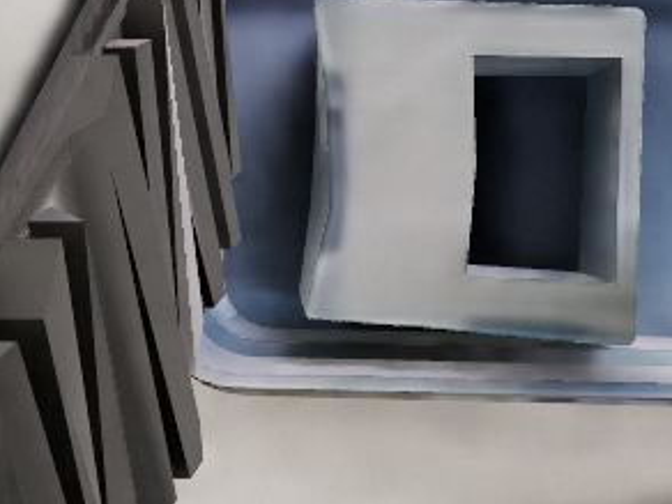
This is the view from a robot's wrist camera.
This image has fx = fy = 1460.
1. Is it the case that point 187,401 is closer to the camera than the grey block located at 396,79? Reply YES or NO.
YES.
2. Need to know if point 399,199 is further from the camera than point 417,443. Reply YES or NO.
NO.
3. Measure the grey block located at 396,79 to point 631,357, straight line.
Roughly 28 mm in a straight line.
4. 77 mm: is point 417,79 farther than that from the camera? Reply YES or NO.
YES.
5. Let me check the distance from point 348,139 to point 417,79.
It's about 7 mm.
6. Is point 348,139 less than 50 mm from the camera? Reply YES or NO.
NO.
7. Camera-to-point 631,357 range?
It's about 110 mm away.
